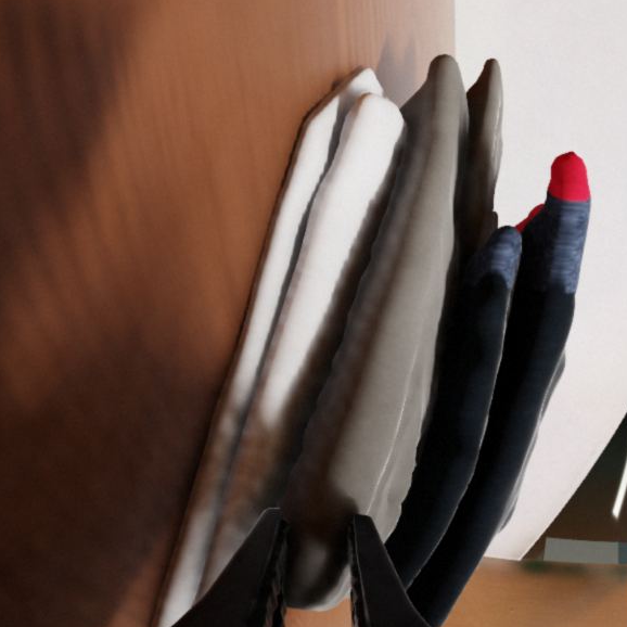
Which of these is closer to the viewer: the surface at (480, 484) or the surface at (295, 520)?
Answer:
the surface at (295, 520)
Which of these is closer to the viewer: the surface at (239, 498) or the dark folded clothing near (452, 539)?
Answer:
the surface at (239, 498)
Which of these is closer to the viewer: the surface at (17, 404) or the surface at (449, 210)?
Answer:
the surface at (17, 404)
How far into the scene is the surface at (458, 104), counting from the camera? No need to be exact.
Answer:
approx. 15 cm
Depth estimate for the surface at (407, 577), please. No need to be exact.
Answer:
approx. 16 cm
How far is it from the dark folded clothing near (452, 539) over to the surface at (449, 210)? No need to be exact.
Answer:
approx. 14 cm
